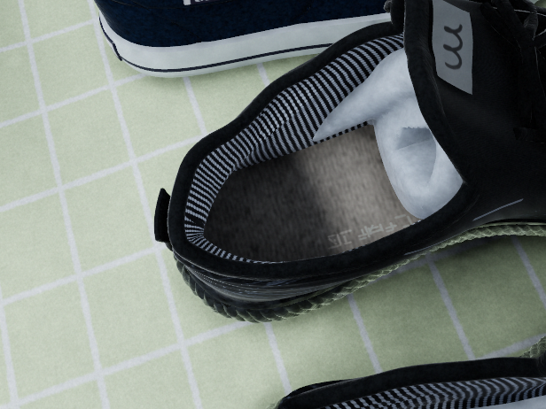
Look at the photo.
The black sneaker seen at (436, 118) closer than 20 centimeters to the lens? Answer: Yes
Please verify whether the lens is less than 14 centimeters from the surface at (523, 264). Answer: No
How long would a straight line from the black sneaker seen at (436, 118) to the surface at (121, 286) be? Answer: Between the black sneaker seen at (436, 118) and the surface at (121, 286), the distance is 17 centimeters.
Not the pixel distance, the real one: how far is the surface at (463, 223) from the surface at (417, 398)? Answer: A straight line from the surface at (463, 223) to the surface at (417, 398) would be 6 centimeters long.
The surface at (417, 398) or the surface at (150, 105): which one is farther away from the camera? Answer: Of the pair the surface at (417, 398) and the surface at (150, 105), the one farther out is the surface at (150, 105).
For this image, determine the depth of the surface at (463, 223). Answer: In camera coordinates, the surface at (463, 223) has a depth of 18 centimeters.
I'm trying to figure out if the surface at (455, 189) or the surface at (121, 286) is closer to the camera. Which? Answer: Between the surface at (121, 286) and the surface at (455, 189), the nearer to the camera turns out to be the surface at (455, 189).
